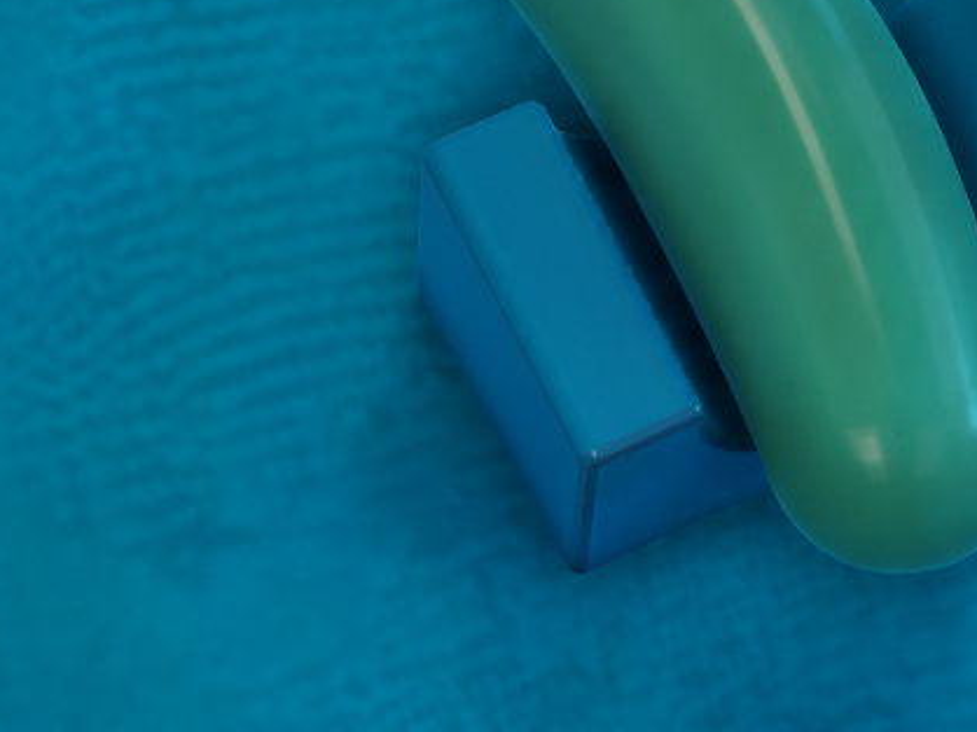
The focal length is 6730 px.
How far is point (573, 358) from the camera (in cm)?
52.6
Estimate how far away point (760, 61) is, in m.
0.529
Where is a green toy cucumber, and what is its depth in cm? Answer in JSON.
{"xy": [833, 384], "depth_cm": 52.1}
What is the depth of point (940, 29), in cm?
55.2
